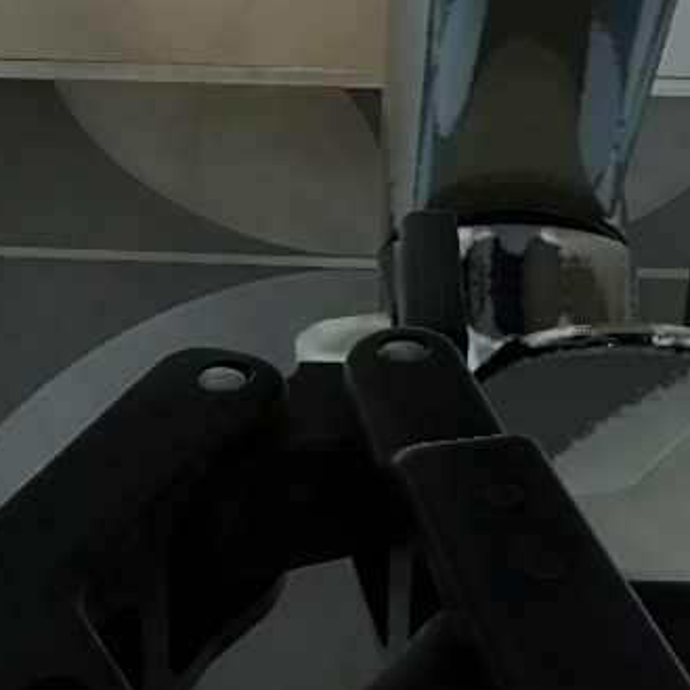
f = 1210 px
<question>How far into the scene is pixel (114,225), counting from the camera? Report lengths in centimetres.</question>
<answer>Maybe 31.3 cm.</answer>
<question>does pixel (483,424) exceed 20 cm in distance from the camera
(yes/no)</question>
<answer>no</answer>
<question>What's the distance from my viewpoint to pixel (275,162)? Report lengths in centimetres.</question>
<answer>About 32.4 cm.</answer>
